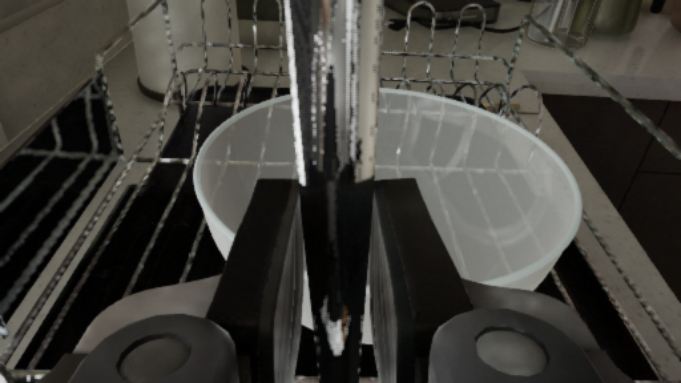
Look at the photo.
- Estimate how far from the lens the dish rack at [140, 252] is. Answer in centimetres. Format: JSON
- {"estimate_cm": 30.9}
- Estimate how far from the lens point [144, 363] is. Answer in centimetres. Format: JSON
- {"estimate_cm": 3.6}
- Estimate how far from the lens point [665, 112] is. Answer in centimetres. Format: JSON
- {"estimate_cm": 85.3}
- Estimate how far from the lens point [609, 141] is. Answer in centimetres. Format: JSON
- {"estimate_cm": 88.9}
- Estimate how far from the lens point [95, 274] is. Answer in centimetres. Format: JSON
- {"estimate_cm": 29.5}
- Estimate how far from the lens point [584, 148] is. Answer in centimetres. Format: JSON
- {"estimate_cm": 89.8}
